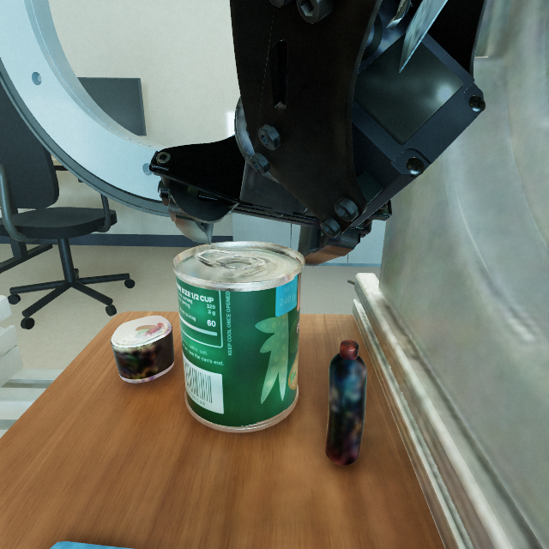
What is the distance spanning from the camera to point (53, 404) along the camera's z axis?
209mm

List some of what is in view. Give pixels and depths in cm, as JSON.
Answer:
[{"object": "small dark cylinder", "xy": [344, 402], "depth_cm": 16.0}, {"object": "large green tin can", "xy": [246, 345], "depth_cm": 17.3}]

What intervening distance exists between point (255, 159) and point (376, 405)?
170 millimetres

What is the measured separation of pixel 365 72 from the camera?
0.074 m

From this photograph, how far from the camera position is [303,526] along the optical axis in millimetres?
145

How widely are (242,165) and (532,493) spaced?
0.144m

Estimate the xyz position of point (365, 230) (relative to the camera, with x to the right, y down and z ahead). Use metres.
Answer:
(0.043, -0.021, 0.174)

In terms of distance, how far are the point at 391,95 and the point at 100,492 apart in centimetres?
18.2

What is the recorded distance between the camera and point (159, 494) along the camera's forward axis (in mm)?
157

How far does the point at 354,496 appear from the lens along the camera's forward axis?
158mm

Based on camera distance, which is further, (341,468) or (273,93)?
(341,468)

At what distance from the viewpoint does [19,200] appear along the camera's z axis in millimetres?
1622

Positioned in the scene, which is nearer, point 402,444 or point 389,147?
point 389,147

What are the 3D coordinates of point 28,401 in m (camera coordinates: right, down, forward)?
(-0.159, 0.082, 0.239)

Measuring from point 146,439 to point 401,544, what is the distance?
0.122m

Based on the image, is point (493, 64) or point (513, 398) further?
point (493, 64)

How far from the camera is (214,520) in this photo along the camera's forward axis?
14.7 centimetres

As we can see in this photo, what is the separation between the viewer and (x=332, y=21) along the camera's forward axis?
5.1cm
